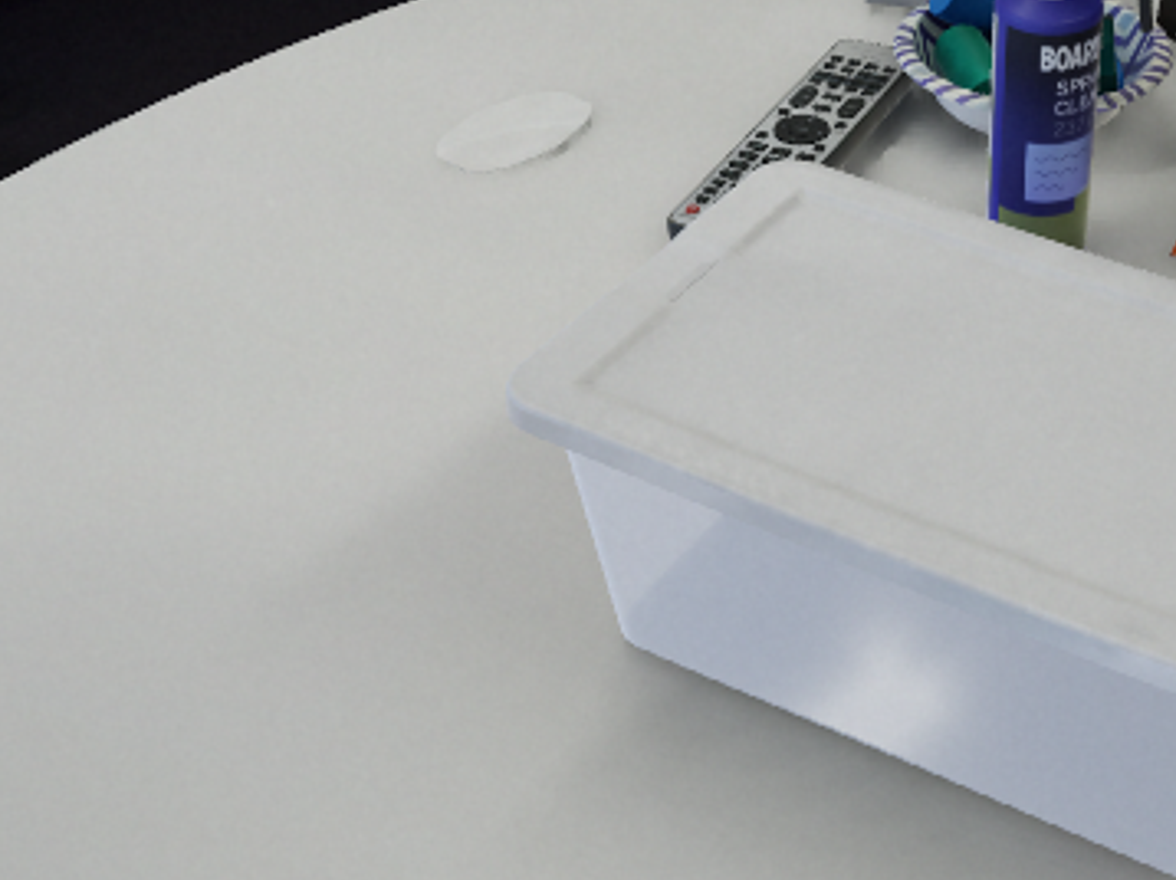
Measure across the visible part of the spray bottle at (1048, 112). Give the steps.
Actual size ~ 5.1 cm
Endpoints: (989, 108), (1096, 116)
Size in the image = sqrt((1096 - 989)**2 + (116 - 108)**2) = 107 px
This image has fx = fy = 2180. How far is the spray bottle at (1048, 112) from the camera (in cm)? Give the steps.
Depth = focal length * actual size / size in the image = 2180 * 5.1 / 107 = 103.9 cm
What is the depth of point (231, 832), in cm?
77.1
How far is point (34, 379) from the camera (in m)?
0.982
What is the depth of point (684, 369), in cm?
79.3
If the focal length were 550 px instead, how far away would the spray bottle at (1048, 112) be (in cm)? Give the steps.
Depth = focal length * actual size / size in the image = 550 * 5.1 / 107 = 26.2 cm
